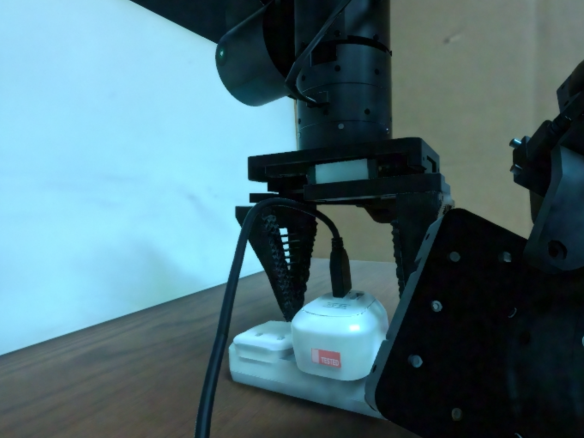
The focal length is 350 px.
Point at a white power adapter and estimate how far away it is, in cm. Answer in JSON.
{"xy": [351, 352], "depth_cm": 18.2}
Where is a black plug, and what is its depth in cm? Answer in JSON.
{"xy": [338, 260], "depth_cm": 21.6}
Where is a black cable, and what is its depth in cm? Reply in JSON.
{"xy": [206, 396], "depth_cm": 10.2}
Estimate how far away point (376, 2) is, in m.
0.188
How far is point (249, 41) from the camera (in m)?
0.228
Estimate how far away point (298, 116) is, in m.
0.203
